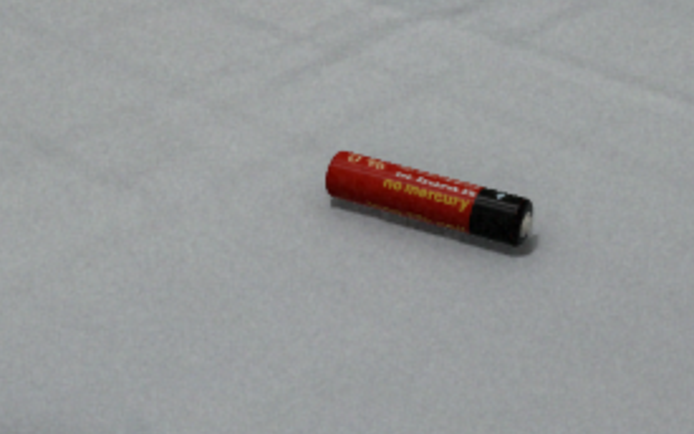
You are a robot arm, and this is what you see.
> Where along the depth axis is point (210, 392), counting from the camera? Measure in centimeters. A rough figure will do. Number only.
29
> Would point (594, 102) be farther from the viewpoint than point (369, 246)?
Yes
> Point (364, 147) to point (609, 397), how far? Measure in centimeters. A rough figure will do. Number only.
10
> What's the z-distance of point (364, 147) from the camera? Measure in centimeters. A rough figure will do. Number only.
38
> dist point (589, 218) to point (314, 261)? Measure in centimeters. A rough figure will do. Number only.
6
> Find the distance between point (314, 261) and the camera. Measure in centimeters. A rough figure will do. Number only.
33
> Need to know the nearer one: point (589, 218) or point (609, 397).
point (609, 397)
